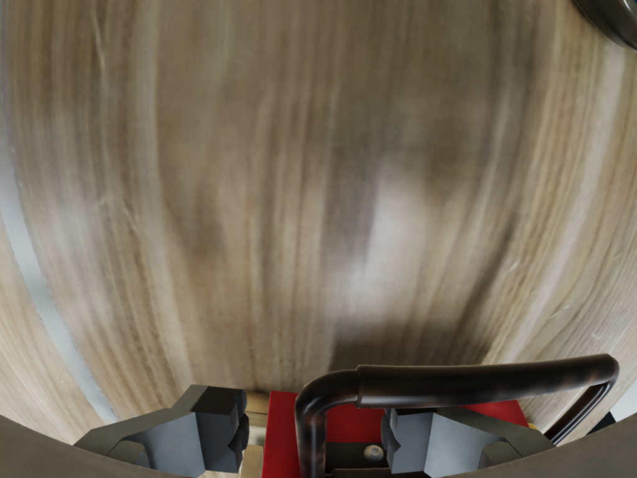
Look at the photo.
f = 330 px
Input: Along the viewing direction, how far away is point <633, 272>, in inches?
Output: Approximately 5.2 inches.
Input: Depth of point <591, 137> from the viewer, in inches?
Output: Approximately 3.8 inches.
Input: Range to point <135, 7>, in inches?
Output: Approximately 3.0 inches.
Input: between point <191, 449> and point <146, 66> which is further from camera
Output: Point <146, 66>.
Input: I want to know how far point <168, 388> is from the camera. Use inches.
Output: Approximately 6.4 inches.
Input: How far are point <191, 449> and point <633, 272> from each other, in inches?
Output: Approximately 8.9 inches.
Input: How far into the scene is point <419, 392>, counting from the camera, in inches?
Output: Approximately 2.3 inches.
